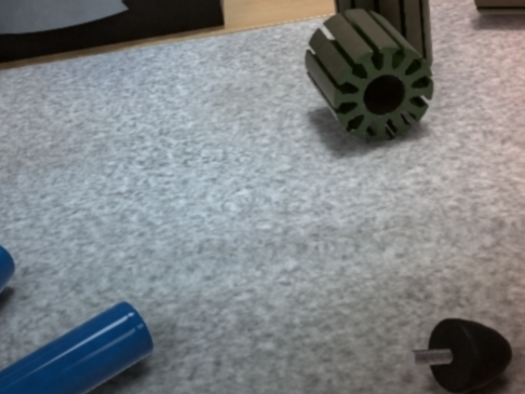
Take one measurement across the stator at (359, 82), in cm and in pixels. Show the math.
Physical span ≈ 3.8 cm
Edge pixels: (331, 111), (404, 39)
Apparent span = √((404 - 331)² + (111 - 39)²) = 103 px
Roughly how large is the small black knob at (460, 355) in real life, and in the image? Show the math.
Physical span ≈ 2.0 cm
Edge pixels: (433, 328), (488, 383)
Apparent span = √((488 - 433)² + (383 - 328)²) = 78 px
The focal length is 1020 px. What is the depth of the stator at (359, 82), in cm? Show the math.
Depth = focal length · physical span / apparent span = 1020 · 3.8 / 103 = 37.6 cm
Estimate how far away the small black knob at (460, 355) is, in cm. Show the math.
Depth = focal length · physical span / apparent span = 1020 · 2.0 / 78 = 26.2 cm
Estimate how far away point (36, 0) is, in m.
0.522
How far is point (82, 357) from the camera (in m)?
0.292
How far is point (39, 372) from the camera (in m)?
0.288
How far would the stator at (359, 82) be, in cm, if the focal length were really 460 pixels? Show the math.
Depth = focal length · physical span / apparent span = 460 · 3.8 / 103 = 17.0 cm
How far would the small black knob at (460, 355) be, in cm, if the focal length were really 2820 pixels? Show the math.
Depth = focal length · physical span / apparent span = 2820 · 2.0 / 78 = 72.3 cm
